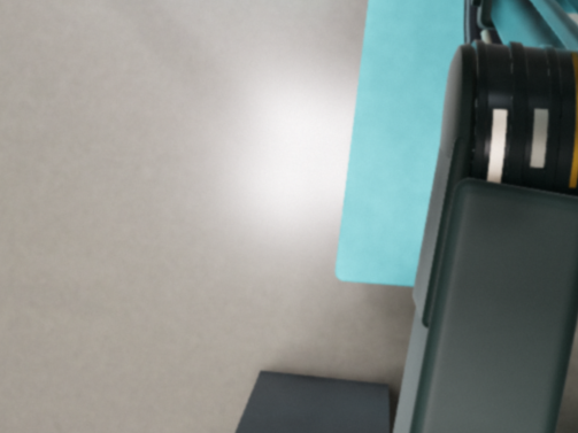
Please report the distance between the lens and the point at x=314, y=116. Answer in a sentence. Measured from the camera, the point at x=314, y=116 is 1087 mm away.
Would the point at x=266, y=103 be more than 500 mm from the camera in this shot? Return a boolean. true
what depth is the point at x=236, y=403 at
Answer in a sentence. By my estimate, the point at x=236, y=403 is 1138 mm from the camera.
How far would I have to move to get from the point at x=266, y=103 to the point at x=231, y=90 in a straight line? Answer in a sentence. The estimated distance from the point at x=231, y=90 to the point at x=266, y=103 is 39 mm.
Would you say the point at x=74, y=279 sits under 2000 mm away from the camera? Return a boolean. true
